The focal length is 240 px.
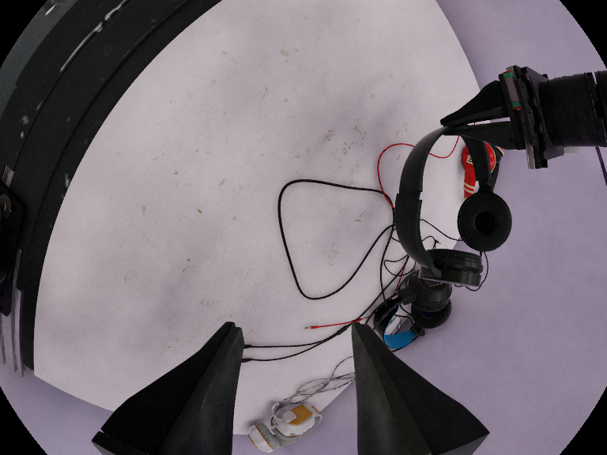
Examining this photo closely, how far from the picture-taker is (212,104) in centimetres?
21.9

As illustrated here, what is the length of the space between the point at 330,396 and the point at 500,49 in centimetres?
100.1

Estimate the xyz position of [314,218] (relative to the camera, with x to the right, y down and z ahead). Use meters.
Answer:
(0.016, -0.012, 0.322)

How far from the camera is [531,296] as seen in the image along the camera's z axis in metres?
0.33

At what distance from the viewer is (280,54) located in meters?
0.23

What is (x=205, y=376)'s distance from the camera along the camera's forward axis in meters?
0.07

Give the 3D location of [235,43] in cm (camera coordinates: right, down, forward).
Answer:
(-7.7, -20.9, 20.2)

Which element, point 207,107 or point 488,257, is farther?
point 488,257

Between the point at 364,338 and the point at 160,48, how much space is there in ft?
1.06

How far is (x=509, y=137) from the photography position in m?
0.12

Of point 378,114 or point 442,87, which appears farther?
point 442,87

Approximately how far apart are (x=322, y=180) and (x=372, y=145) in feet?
0.33

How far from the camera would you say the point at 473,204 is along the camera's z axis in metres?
0.23

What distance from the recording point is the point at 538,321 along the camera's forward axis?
0.946 ft

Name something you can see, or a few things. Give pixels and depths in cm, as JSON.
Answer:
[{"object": "white headphones", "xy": [297, 417], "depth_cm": 39.9}, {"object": "black headphones", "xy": [435, 261], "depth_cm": 20.5}]

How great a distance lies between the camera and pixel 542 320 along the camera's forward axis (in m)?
0.28

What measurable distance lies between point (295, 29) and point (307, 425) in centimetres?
70.8

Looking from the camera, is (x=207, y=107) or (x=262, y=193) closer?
(x=207, y=107)
